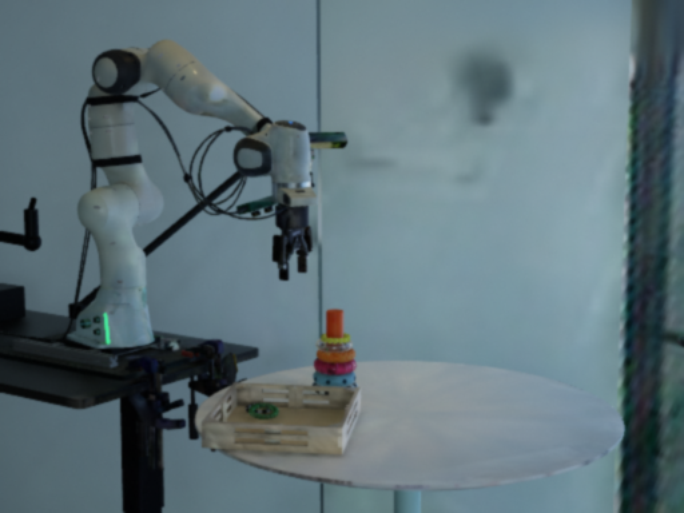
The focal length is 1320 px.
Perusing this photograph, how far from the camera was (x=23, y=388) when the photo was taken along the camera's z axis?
2.962 m

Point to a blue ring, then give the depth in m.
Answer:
[348, 380], 2.961 m

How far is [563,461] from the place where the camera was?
2541 millimetres

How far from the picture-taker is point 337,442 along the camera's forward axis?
257.1 cm

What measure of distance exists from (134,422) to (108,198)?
0.548 m

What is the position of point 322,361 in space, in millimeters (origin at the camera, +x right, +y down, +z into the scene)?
(-44, 236, 2969)

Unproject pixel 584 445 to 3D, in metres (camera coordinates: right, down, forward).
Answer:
(0.485, 0.378, 2.639)

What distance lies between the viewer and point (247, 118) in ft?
10.024

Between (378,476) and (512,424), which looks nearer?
(378,476)

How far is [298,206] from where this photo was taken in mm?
2963

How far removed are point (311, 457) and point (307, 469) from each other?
7.1cm

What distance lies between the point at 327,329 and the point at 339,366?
0.089 m

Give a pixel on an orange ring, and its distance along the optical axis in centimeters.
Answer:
(346, 357), 295.5 centimeters

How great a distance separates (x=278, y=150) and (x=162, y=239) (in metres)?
0.983

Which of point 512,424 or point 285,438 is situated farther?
point 512,424

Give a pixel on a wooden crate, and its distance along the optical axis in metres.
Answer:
[306, 433], 2.695 metres

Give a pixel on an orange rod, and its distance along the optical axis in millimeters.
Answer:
(333, 317), 2957 millimeters

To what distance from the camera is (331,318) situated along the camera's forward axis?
9.707 feet

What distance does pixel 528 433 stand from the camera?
2717 mm

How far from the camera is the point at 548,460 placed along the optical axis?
8.361 ft
